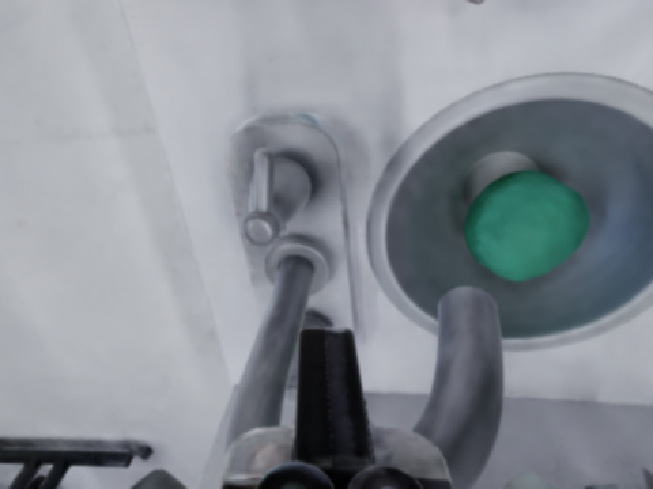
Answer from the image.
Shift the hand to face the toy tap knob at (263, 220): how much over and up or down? Left: 0.8 in, then up: 0.1 in
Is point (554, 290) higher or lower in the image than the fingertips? Higher
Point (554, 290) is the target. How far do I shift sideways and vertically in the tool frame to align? Right: 6.0 in, then down: 3.0 in
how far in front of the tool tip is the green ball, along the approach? 5.4 in
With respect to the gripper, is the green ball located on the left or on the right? Right
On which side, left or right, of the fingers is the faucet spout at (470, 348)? Right
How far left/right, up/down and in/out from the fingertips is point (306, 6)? Left: 0.2 in, then up: 3.1 in, then forward: 5.3 in
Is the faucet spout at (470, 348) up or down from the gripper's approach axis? Down
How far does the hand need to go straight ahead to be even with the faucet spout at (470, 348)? 0.7 in
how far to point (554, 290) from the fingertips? 9.1 in
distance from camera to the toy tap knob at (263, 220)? 7.0 in
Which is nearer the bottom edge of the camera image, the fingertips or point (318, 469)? Point (318, 469)
